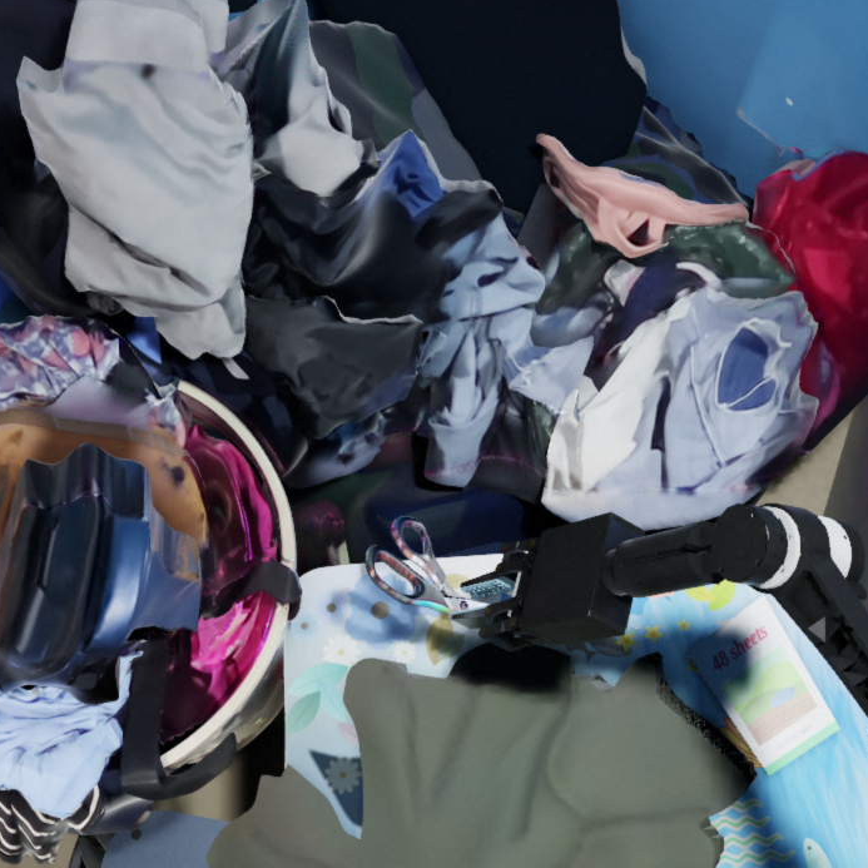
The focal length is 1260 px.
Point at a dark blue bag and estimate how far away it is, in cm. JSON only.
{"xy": [58, 545], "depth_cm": 114.9}
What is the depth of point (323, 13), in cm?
184.5
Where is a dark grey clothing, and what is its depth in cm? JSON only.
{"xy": [383, 362], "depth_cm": 145.2}
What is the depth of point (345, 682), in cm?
131.5
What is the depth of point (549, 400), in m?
1.572
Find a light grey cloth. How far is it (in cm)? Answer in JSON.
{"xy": [114, 128], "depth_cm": 119.3}
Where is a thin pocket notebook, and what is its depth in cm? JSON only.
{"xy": [755, 678], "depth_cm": 129.8}
